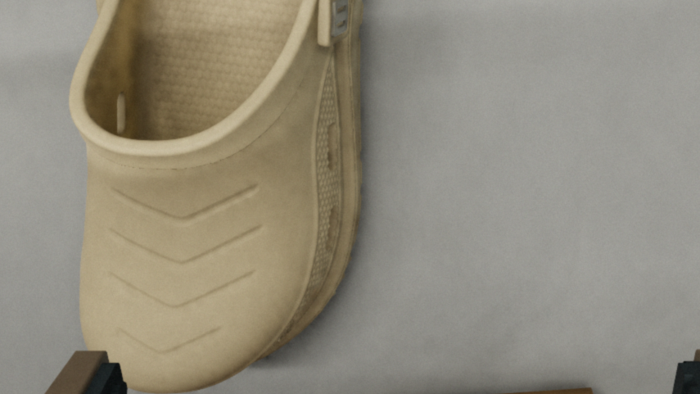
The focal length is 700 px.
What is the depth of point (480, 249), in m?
0.330
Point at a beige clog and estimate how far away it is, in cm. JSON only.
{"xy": [239, 145], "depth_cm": 24.0}
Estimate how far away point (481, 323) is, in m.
0.336
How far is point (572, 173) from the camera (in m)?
0.322
